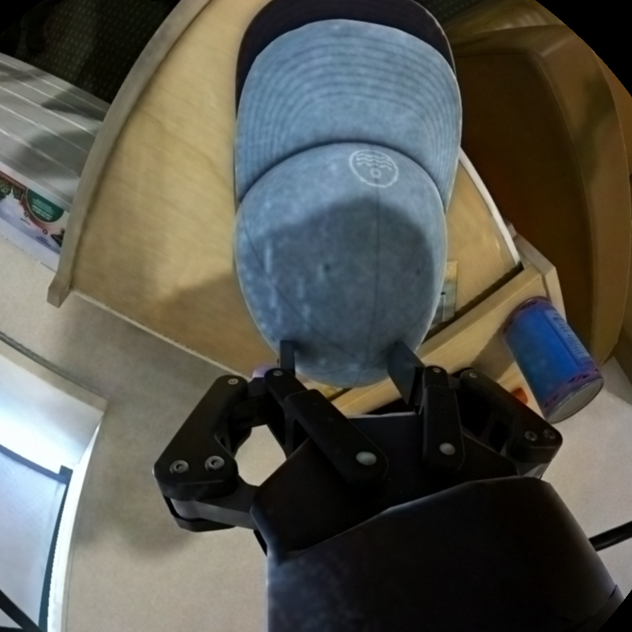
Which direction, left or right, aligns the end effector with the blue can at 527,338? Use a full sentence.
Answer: The lateral correction needed for the blue can at 527,338 is to the right.
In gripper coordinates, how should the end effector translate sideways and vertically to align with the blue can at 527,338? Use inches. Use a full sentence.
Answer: To center the blue can at 527,338 on the tool axis, the gripper moves 8.1 in to the right and 0.4 in down.
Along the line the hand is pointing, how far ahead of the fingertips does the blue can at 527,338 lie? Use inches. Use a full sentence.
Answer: The axial distance from the jaws to the blue can at 527,338 is 1.9 in.
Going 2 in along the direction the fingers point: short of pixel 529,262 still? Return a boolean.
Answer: true
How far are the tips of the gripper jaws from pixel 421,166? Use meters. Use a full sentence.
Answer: Pixel 421,166 is located 0.132 m from the end effector's fingertips.
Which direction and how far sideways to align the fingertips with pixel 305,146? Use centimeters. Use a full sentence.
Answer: The lateral offset of pixel 305,146 from the gripper fingertips is 2.1 cm to the left.
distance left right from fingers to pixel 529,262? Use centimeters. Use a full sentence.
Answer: In the left-right direction, pixel 529,262 is displaced from the claw by 22.4 cm to the right.
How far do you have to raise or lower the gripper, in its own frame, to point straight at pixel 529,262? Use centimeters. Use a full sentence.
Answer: The up/down offset of pixel 529,262 from the tool axis, in the gripper's own frame, is 6.0 cm up.
